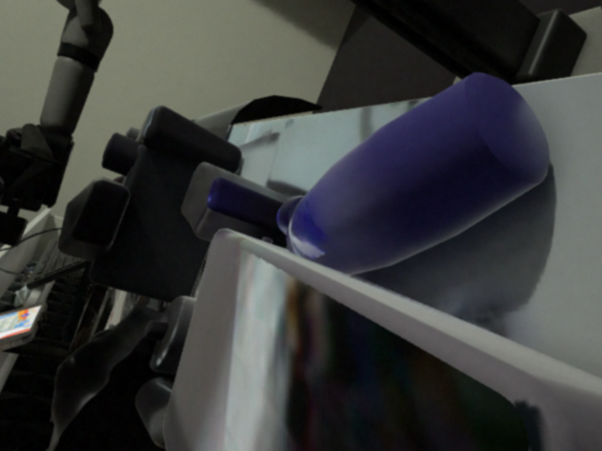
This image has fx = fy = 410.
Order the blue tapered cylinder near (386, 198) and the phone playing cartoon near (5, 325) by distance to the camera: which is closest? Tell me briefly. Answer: Closer: the blue tapered cylinder
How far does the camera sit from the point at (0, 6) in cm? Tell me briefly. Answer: 158.4 cm from the camera.
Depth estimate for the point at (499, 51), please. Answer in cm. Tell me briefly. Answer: Close to 68.3 cm.
